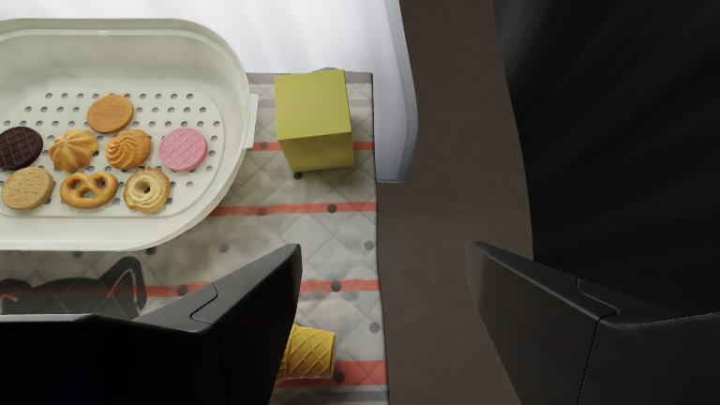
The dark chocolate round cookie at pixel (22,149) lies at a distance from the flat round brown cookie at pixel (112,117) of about 8.4 cm.
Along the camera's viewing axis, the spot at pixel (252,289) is 6.8 cm out.
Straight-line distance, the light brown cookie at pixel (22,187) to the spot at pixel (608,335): 42.6 cm.
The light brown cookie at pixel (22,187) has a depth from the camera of 30.6 cm.
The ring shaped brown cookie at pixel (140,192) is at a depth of 30.8 cm.
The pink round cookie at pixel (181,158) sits 31.6 cm from the camera.
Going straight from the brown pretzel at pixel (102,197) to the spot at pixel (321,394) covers 25.4 cm.
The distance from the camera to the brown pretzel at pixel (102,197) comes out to 30.3 cm.
